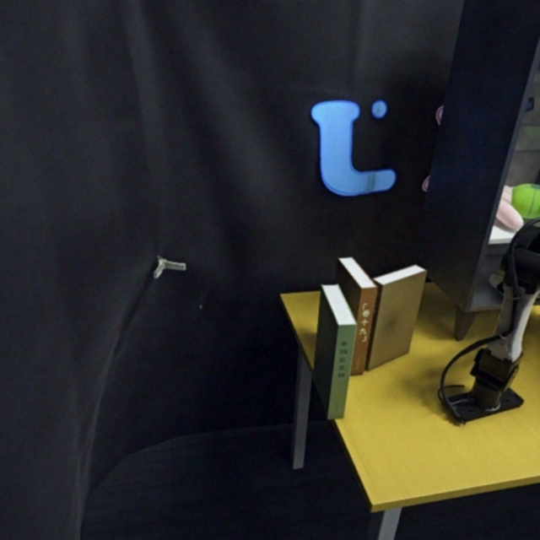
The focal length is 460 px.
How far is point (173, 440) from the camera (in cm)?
194.2
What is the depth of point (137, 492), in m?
1.719
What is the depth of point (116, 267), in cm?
109.1
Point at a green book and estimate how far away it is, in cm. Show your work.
Pixel: (336, 309)
Endpoints: (328, 419), (340, 289)
Apparent size = √((340 - 328)² + (419 - 289)²) = 131 px
Real size ≈ 30.3 cm
Distance from the camera = focal length × real size / apparent size = 460 × 30.3 / 131 = 106.4 cm
